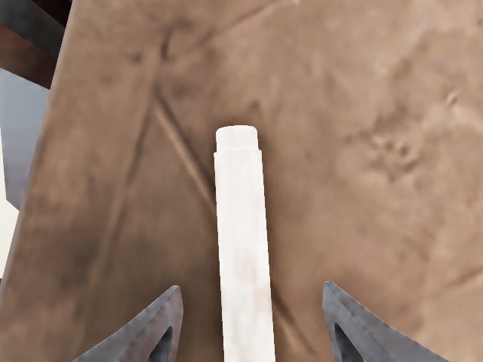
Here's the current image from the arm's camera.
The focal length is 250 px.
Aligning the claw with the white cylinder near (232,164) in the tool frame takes one centimetre to the left and five centimetres up.
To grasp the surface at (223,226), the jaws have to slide left.
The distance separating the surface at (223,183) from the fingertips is five centimetres.
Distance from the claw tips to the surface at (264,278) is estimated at one centimetre.
